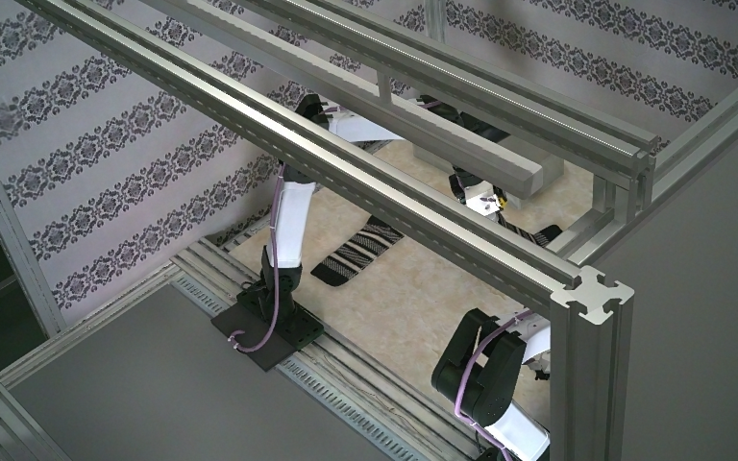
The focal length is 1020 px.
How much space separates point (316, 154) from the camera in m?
0.805

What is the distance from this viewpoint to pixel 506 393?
1314 millimetres

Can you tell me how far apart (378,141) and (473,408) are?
1236 millimetres

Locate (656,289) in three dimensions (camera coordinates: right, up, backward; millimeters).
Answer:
(216, -44, -764)

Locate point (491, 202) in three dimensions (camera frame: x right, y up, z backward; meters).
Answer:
(0.215, 0.050, -1.787)

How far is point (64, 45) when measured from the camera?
5.765 ft

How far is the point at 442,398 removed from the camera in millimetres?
1786

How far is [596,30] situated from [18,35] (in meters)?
1.112

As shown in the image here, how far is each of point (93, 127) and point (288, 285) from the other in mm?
461

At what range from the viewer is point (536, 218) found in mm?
2107

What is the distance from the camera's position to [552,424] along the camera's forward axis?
744 millimetres

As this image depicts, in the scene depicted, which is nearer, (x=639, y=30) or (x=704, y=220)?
(x=704, y=220)

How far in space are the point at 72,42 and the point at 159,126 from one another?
0.877 feet

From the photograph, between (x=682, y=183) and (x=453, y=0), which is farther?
(x=453, y=0)

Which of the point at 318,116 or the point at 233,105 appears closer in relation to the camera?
the point at 233,105

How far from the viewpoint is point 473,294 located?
196.6cm

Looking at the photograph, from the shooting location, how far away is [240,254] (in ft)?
6.983

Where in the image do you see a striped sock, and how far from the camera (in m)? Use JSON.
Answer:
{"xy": [336, 266], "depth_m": 2.062}
